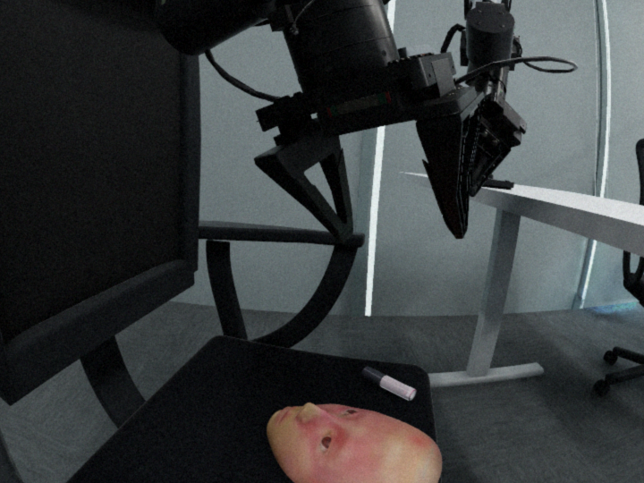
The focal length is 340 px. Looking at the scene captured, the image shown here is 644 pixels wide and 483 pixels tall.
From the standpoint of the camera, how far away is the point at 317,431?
0.324 m

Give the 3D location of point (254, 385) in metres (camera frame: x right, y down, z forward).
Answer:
(-0.104, 0.211, 0.471)

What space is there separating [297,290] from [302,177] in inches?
63.65

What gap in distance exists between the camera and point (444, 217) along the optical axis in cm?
17.2

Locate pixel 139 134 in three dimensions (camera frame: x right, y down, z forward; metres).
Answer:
(-0.262, -0.145, 0.424)

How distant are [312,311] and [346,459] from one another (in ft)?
1.042

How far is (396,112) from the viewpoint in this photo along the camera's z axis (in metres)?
0.136

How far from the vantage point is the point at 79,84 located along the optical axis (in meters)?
0.311

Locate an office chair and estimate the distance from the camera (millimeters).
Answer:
(40,148), 267 millimeters

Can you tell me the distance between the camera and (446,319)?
5.821 feet

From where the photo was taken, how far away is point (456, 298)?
5.906 feet

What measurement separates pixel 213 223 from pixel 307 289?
4.041 ft

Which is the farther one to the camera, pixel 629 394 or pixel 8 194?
pixel 629 394

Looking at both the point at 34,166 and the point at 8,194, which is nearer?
the point at 8,194

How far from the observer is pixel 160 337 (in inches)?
56.29

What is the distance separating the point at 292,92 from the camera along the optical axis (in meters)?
1.555

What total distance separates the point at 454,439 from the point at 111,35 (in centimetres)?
127.3
